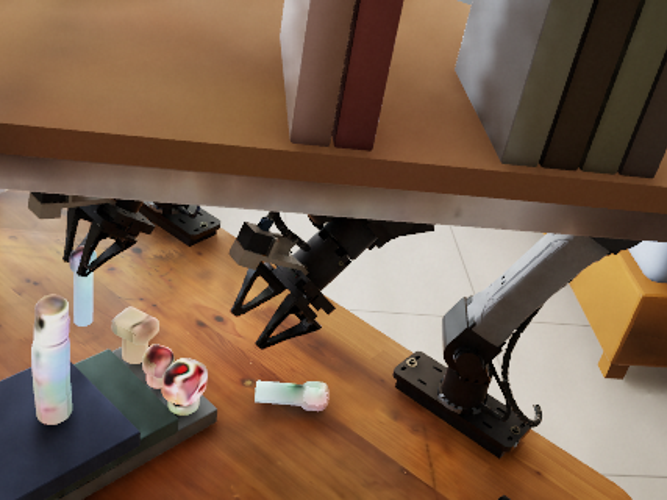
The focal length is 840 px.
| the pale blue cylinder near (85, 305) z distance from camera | 1.06 meters |
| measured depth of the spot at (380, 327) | 2.50 meters |
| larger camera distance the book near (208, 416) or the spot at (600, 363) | The spot at (600, 363) |
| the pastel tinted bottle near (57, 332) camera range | 0.90 meters |
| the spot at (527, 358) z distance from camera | 2.49 meters |
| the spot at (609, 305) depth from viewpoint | 2.45 meters |
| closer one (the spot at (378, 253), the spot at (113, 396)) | The spot at (113, 396) |
